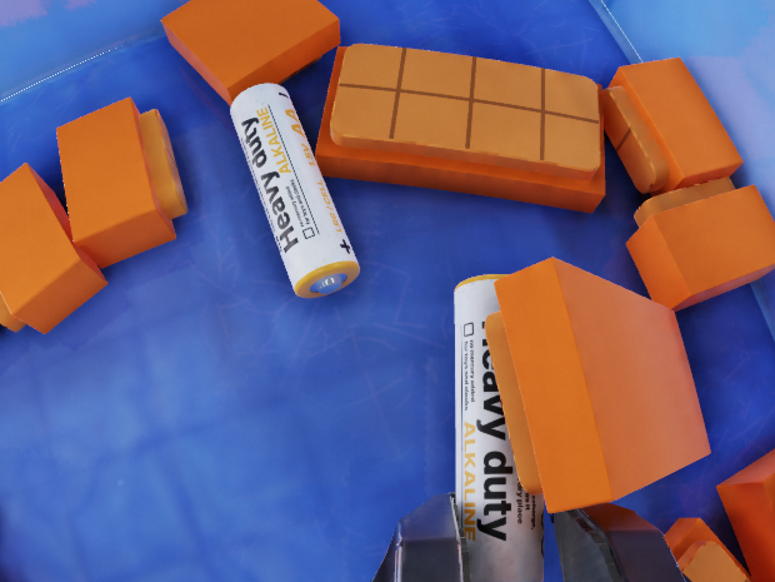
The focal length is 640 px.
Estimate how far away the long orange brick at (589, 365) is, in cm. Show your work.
Actual span: about 3.2 cm
Edges: (564, 261), (622, 496)
Apparent span = sqrt((622 - 564)^2 + (496 - 261)^2) = 242 px
Depth = focal length * actual span / apparent span = 640 * 3.2 / 242 = 8.5 cm
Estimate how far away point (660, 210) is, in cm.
12.6
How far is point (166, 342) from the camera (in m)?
0.131
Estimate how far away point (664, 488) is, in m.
0.128
